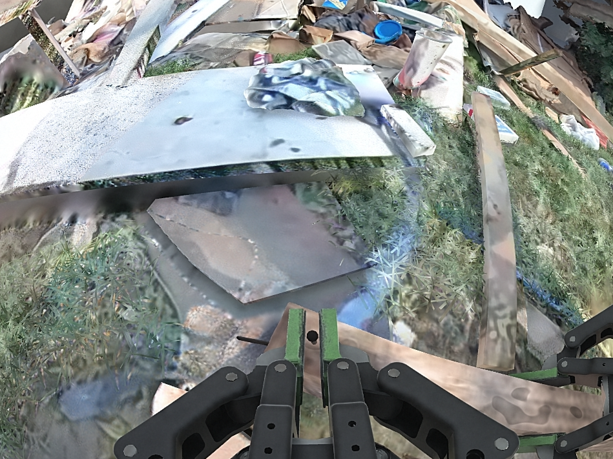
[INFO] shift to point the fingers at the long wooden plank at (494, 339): Right: 14.9 cm and down: 6.1 cm.
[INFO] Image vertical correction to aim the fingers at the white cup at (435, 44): Up.
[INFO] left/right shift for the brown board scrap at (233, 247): Left: 7.0 cm.
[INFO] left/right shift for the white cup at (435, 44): Right: 17.0 cm.
